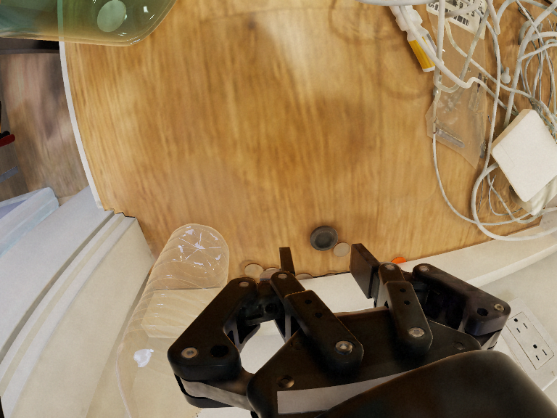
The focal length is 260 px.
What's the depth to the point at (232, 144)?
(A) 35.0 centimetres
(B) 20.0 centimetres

(B)

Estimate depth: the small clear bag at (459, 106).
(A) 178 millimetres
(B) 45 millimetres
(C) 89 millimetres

(A)

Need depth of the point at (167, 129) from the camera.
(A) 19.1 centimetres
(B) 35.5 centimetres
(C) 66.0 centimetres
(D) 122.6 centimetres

(A)

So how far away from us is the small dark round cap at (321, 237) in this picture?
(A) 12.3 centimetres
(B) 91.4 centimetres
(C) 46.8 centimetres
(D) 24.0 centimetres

(D)

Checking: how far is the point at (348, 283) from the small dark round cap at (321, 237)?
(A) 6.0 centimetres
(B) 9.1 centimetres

(A)

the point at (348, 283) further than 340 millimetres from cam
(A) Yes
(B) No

(B)

